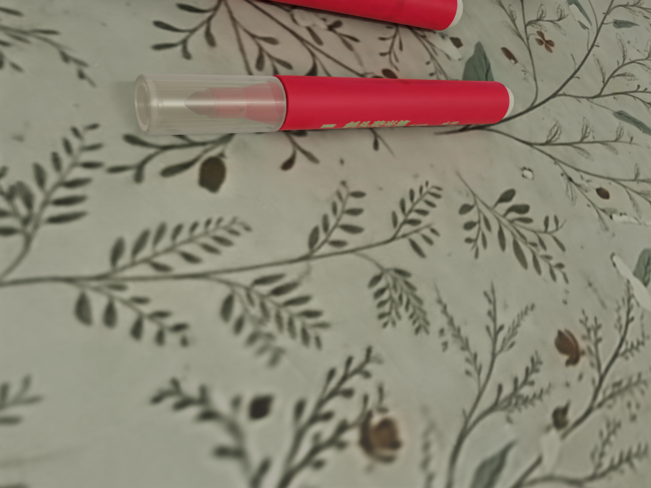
| pixel (x=580, y=184) z distance from camera | 0.223 m |
| farther from lens, pixel (x=489, y=405) or pixel (x=649, y=361) | pixel (x=649, y=361) |
| farther from viewpoint pixel (x=146, y=304) vs pixel (x=254, y=160) | pixel (x=254, y=160) |
| depth to pixel (x=526, y=456) | 0.155 m |
| pixel (x=417, y=281) distance to camera | 0.162 m |
| direct distance pixel (x=254, y=160)–pixel (x=417, y=281) | 0.059 m |
| d(pixel (x=489, y=405), pixel (x=649, y=361)) | 0.082 m |
